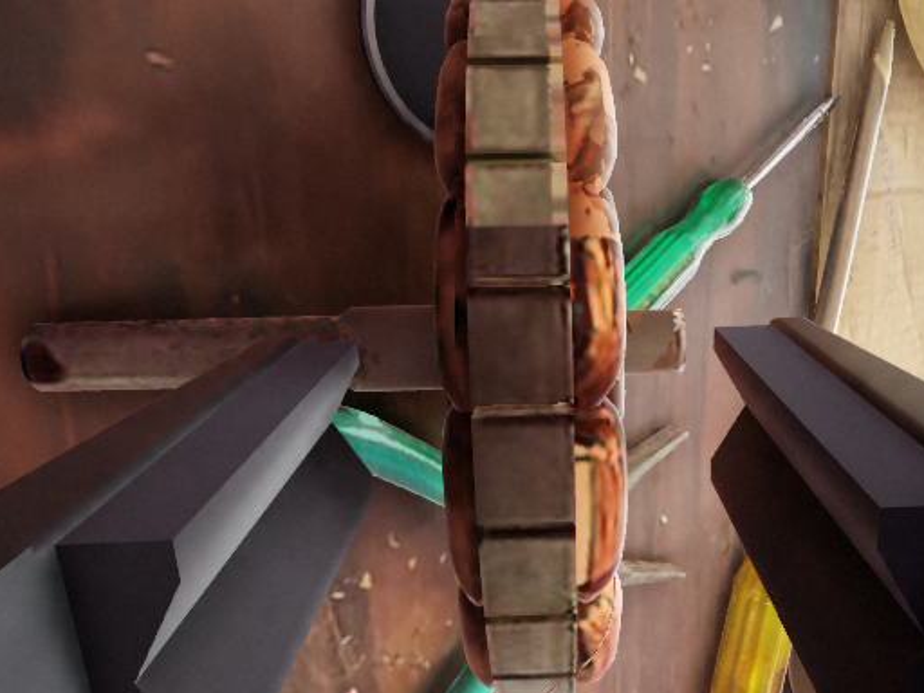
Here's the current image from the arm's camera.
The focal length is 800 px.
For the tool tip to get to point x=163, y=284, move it 0.08 m left, 0.01 m up and 0.07 m forward.
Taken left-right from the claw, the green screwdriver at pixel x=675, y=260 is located 0.04 m right.
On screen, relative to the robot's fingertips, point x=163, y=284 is higher.
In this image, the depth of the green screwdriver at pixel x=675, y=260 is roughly 0.23 m.
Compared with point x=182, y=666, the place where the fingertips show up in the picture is higher.
